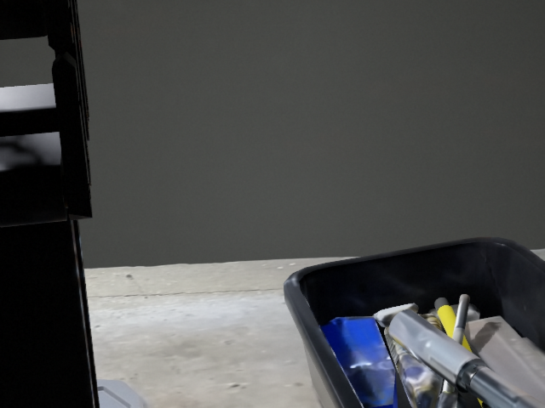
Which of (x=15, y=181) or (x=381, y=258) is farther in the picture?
(x=381, y=258)

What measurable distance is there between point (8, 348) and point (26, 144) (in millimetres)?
45

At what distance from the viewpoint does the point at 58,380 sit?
0.674ft

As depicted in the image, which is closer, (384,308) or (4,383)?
(4,383)

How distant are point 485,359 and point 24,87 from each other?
24.0cm

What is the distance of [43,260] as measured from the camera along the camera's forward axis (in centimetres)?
19.4

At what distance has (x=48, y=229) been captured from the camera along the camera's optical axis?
192mm

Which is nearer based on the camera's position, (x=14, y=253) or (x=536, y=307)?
(x=14, y=253)

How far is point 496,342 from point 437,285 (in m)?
0.045

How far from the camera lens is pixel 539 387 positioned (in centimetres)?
37.4

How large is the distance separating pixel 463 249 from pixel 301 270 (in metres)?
0.077

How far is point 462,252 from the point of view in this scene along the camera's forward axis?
0.444m

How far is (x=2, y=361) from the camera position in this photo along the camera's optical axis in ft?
0.660

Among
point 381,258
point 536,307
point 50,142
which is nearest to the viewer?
point 50,142

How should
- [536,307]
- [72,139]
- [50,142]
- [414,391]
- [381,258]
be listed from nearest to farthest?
[72,139], [50,142], [414,391], [536,307], [381,258]

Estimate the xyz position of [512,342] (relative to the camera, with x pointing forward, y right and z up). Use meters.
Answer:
(0.409, 0.103, -0.060)

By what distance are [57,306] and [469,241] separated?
0.282m

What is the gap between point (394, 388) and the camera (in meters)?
0.370

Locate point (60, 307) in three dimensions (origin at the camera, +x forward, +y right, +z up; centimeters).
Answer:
(19.9, -4.4, -2.2)

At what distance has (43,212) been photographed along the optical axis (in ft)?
0.552

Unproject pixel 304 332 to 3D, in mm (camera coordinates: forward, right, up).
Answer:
(376, 13, -51)

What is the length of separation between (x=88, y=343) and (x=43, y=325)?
3.8cm

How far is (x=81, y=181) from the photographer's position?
16.8 centimetres
